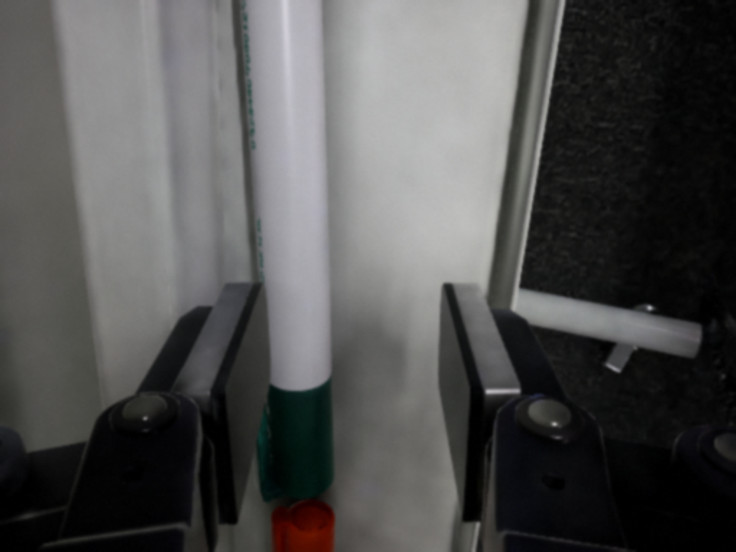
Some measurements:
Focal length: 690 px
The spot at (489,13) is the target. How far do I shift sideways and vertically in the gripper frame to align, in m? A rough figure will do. Move the gripper 0.03 metres right and 0.05 metres up.
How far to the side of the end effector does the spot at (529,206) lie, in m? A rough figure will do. Approximately 0.04 metres right.
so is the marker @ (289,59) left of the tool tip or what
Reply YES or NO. YES
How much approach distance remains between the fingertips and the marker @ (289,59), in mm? Looks like 36 millimetres.
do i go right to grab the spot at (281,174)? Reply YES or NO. NO
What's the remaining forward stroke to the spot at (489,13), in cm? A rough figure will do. It's 4 centimetres.
